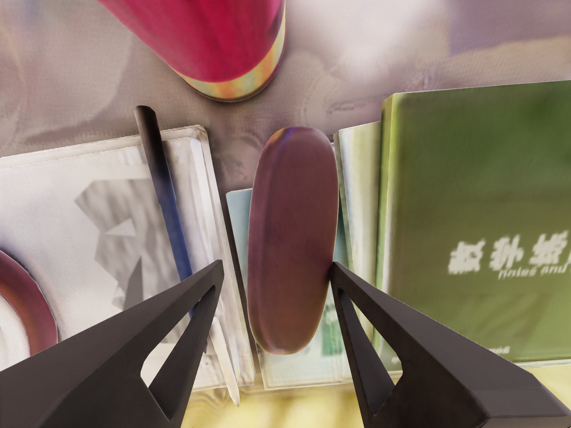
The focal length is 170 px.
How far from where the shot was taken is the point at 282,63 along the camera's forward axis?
0.378ft

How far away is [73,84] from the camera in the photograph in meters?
0.12

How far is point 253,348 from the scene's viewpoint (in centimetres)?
17.9

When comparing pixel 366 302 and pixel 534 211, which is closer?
pixel 366 302

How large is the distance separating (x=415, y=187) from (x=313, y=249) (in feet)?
0.23

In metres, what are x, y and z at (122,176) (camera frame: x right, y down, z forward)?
(-0.097, -0.022, 0.101)

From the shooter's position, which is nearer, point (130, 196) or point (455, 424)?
point (455, 424)

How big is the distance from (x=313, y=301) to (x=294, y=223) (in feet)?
0.18

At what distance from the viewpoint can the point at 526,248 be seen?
111mm

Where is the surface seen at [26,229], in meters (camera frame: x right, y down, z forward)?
(-0.165, 0.010, 0.108)

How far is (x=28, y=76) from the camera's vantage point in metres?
0.12

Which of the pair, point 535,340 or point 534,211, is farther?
point 535,340

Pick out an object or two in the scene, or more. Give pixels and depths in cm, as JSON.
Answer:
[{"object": "book", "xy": [360, 227], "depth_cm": 11.7}, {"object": "white pen", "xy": [213, 333], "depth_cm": 12.2}, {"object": "dark blue pencil", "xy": [155, 141], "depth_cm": 8.9}, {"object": "brown glasses case", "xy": [299, 166], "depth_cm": 8.7}]

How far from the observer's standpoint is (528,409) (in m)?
0.03

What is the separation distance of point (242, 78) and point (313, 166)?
0.214 feet

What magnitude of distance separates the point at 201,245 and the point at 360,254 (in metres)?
0.11

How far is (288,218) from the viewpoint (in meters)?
0.09

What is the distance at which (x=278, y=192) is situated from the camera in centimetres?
9.0
